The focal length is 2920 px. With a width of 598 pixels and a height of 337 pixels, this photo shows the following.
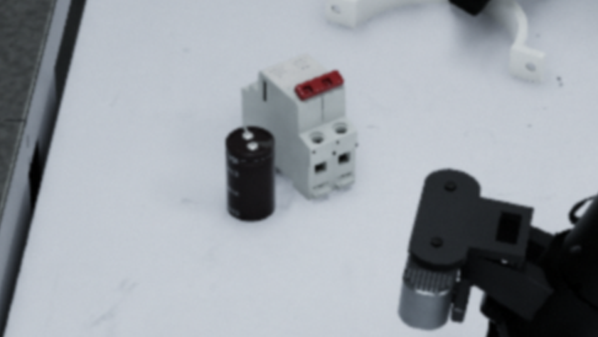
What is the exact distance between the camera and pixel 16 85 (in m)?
1.627

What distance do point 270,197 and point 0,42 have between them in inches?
6.98

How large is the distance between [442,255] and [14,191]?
27.4 cm

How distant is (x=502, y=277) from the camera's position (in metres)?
1.428

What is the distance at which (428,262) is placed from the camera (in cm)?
140.7

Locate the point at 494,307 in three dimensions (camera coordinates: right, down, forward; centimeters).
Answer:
(9.7, 6.9, 145.5)

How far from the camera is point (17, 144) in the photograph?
62.37 inches

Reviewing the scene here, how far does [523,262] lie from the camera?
4.660ft

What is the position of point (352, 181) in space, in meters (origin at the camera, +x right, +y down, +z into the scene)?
(0.031, 0.007, 1.702)

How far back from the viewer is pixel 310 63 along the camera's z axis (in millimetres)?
1695

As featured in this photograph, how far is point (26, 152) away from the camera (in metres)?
1.605

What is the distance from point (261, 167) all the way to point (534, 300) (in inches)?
10.71

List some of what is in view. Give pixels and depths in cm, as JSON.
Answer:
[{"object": "circuit breaker", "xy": [297, 106], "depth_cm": 166.6}, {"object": "dark cylindrical capacitor", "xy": [251, 164], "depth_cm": 165.5}]

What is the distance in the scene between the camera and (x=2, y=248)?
1540 mm
